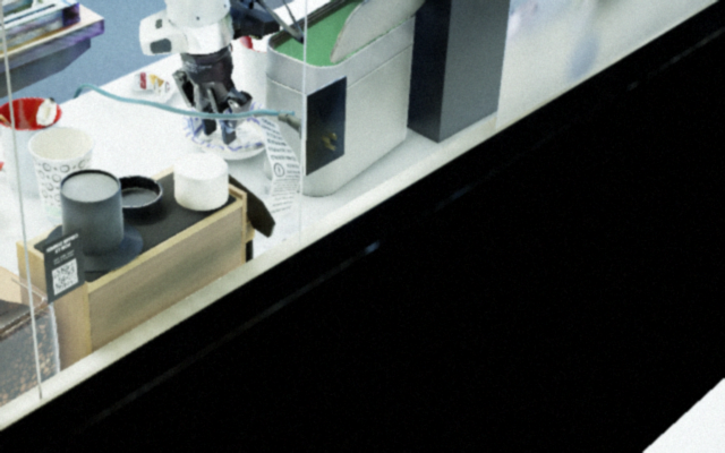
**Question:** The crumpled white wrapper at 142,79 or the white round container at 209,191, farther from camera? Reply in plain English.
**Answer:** The more distant is the crumpled white wrapper.

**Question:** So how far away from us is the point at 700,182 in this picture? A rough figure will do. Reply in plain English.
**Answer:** Approximately 2.6 meters.

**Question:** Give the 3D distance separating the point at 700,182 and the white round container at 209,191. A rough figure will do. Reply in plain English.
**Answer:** Looks like 1.2 meters.

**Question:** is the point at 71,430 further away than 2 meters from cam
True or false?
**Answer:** false

